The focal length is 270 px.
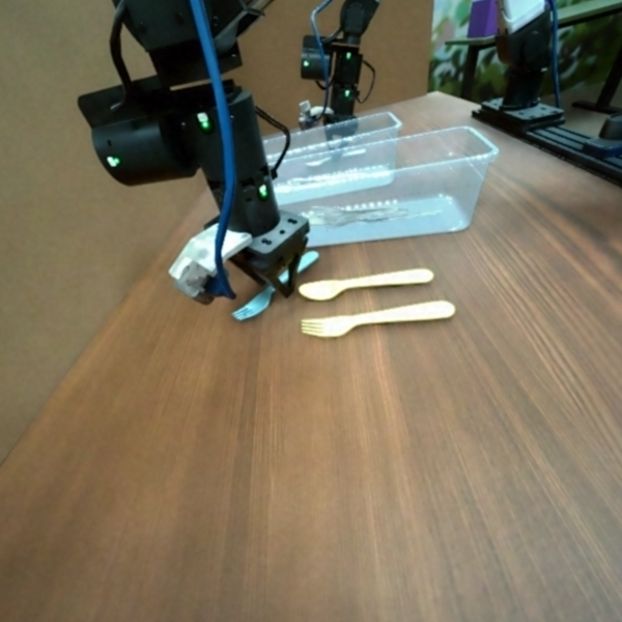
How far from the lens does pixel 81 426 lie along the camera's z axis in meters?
0.271

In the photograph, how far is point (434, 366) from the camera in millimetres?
247

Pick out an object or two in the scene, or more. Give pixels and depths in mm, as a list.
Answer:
- light blue fork (262,304): 345 mm
- cream yellow fork (335,322): 300 mm
- cream yellow spoon (416,277): 317 mm

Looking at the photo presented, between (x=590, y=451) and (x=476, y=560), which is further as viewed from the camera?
(x=590, y=451)

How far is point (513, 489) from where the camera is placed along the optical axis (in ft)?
0.587

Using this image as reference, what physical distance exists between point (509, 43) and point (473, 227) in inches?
16.67

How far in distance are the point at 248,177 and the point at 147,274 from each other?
0.349 meters

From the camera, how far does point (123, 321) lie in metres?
0.381

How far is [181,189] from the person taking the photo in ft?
2.061

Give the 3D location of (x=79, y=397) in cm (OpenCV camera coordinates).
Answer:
(-26.4, 9.7, 29.8)

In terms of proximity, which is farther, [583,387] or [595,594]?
[583,387]

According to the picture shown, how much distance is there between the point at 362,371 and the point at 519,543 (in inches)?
5.57

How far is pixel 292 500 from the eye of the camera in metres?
0.196

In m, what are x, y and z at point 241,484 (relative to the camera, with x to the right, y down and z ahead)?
(-0.055, 0.133, 0.208)

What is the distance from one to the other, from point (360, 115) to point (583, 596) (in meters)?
1.221

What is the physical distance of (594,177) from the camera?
40.7 cm

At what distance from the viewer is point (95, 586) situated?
18.1 centimetres

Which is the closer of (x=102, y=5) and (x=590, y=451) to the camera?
(x=590, y=451)
